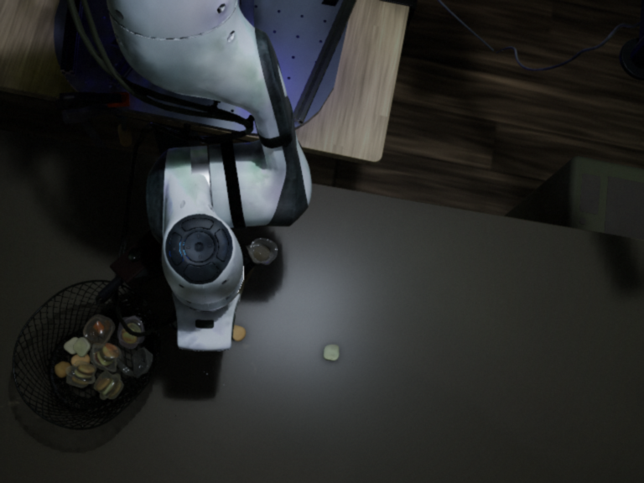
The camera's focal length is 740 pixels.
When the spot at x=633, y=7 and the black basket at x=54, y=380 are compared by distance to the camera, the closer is the black basket at x=54, y=380.
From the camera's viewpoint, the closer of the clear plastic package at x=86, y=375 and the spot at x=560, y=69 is the clear plastic package at x=86, y=375.
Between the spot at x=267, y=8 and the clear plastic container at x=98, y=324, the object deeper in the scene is the spot at x=267, y=8.
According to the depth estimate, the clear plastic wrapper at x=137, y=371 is 1060 millimetres from the camera.
